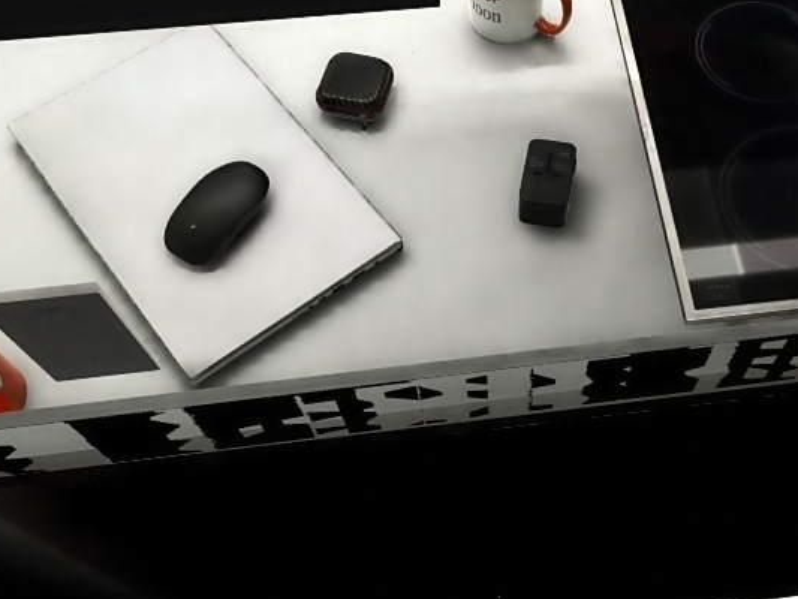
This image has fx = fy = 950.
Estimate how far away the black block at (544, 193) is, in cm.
95.0
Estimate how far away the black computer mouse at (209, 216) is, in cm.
89.5
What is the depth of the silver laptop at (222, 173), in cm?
91.4
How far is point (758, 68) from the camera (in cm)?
102.8
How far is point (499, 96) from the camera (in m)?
1.01
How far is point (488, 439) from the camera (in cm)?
161.7
